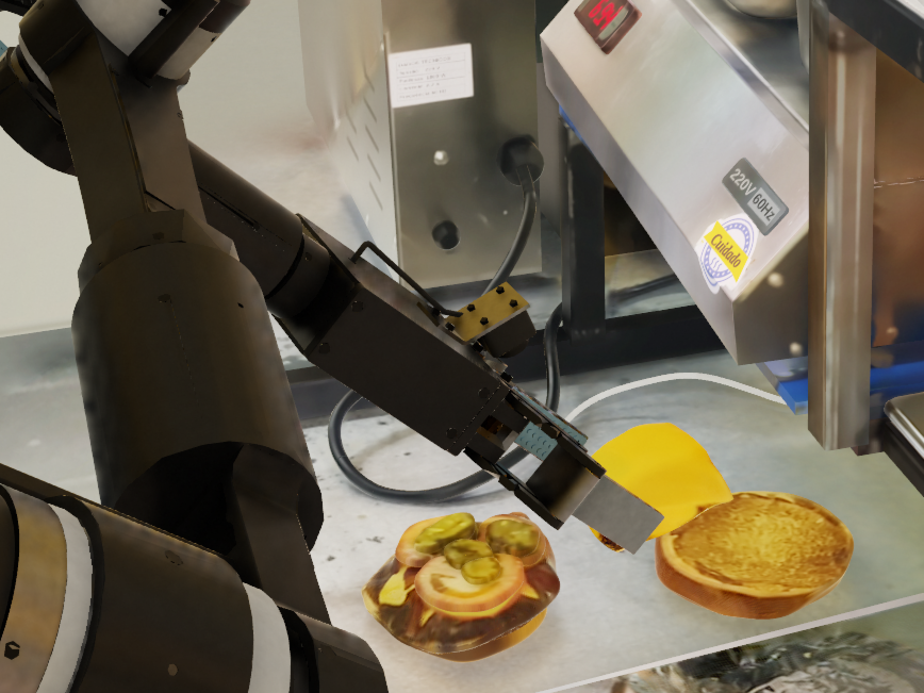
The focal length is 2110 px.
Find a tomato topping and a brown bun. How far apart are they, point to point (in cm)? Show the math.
Tomato topping: pixel (436, 577), depth ~ 129.1 cm
Brown bun: pixel (705, 557), depth ~ 133.4 cm
Offset across the image ~ 17.1 cm
Depth offset = 133.4 - 129.1 = 4.3 cm
Total distance = sqrt(offset across the image**2 + depth offset**2) = sqrt(17.1**2 + 4.3**2) = 17.6 cm
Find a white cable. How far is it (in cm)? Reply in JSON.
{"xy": [659, 379], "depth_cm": 152.7}
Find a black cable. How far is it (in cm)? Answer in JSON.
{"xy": [342, 407], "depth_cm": 151.2}
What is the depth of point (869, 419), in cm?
110.0
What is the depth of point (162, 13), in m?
0.815
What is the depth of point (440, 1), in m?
1.591
